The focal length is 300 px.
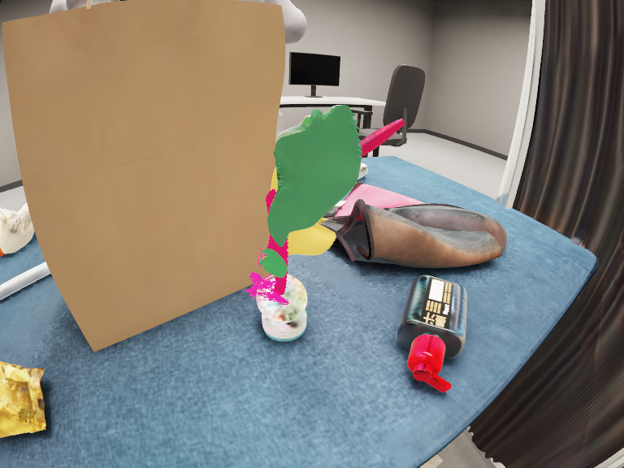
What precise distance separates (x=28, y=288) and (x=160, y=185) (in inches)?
10.33

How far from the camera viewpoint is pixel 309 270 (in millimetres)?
320

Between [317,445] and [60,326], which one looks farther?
[60,326]

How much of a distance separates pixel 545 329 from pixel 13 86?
472 millimetres

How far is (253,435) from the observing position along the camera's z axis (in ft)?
0.516

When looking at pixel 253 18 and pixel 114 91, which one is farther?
pixel 253 18

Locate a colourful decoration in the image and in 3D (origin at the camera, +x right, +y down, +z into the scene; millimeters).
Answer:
(304, 171), at (-4, -33, 155)

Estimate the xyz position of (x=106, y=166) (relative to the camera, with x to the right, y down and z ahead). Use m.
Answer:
(-0.136, -0.045, 0.162)

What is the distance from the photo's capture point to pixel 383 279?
0.308 m

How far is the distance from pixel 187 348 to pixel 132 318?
0.054 meters

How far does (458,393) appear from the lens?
18.3 cm

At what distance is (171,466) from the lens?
129 mm

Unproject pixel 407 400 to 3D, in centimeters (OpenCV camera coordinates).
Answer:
(6.8, 11.8, 18.2)

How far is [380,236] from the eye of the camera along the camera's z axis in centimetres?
29.1

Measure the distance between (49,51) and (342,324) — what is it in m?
0.300

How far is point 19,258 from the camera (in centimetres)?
29.1

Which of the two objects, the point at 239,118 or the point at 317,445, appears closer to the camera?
the point at 317,445

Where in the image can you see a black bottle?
(444, 313)

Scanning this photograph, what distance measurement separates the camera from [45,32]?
9.8 cm

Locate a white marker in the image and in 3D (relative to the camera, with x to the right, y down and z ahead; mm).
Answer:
(9, 287), at (-360, 63, 222)
